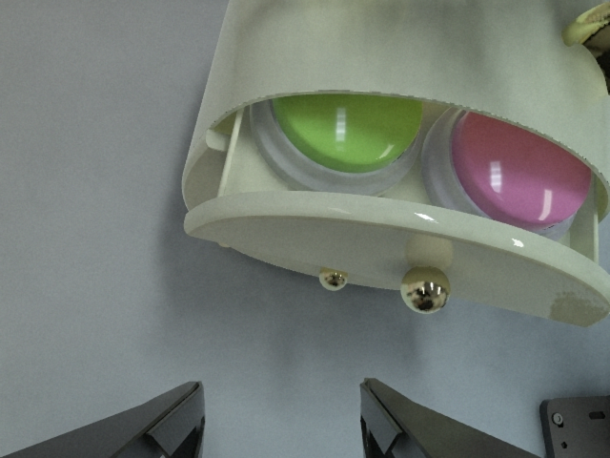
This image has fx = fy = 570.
wrist frame vert delta from the tool axis to the point at (359, 216) ... up 0.048 m
planar fingertip move to the point at (195, 198) ... left 0.057 m, up 0.026 m
up-down alignment to the point at (473, 21), tool frame ... up 0.117 m
axial distance tip to the point at (195, 198) ... 0.168 m
the point at (473, 21) left or right of hand ... right
the point at (359, 216) L/R of the jaws ... right
fingertip plane to the point at (473, 21) ... 0.095 m
